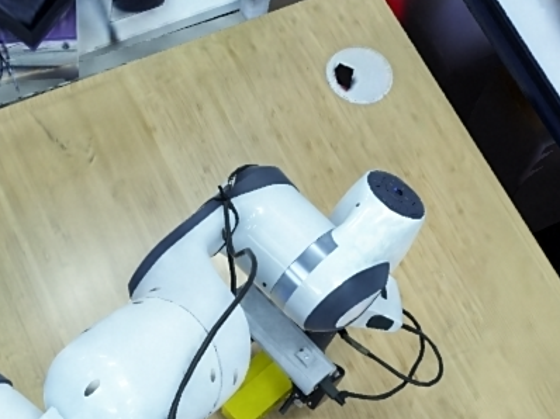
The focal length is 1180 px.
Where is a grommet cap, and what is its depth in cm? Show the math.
Location: (365, 66)
Edge pixels: (328, 73), (390, 73)
Apparent span = 390 - 328 = 62 px
Physical span ≈ 8.8 cm
Distance from the camera = focal length * physical span / apparent span = 1180 * 8.8 / 62 = 167.5 cm
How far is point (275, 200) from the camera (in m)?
1.14
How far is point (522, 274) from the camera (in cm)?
153.8
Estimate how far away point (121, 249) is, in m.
1.49
